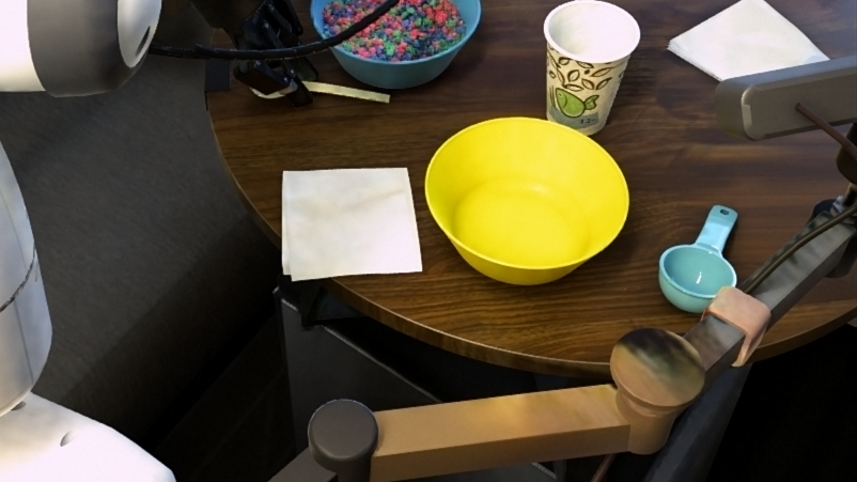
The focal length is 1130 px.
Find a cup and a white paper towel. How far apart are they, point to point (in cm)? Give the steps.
Cup: pixel (579, 79), depth: about 105.9 cm
White paper towel: pixel (368, 208), depth: about 106.6 cm
Gap in the image plane: about 23.1 cm
Depth gap = 106.6 - 105.9 = 0.7 cm
Total distance = sqrt(gap in the image plane^2 + depth gap^2) = sqrt(23.1^2 + 0.7^2) = 23.1 cm
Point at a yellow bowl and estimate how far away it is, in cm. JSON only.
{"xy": [531, 203], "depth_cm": 105.9}
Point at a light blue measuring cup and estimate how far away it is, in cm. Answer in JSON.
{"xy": [682, 280], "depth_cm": 99.2}
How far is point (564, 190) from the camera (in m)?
1.05
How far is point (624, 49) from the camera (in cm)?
109.0
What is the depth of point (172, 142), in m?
2.04
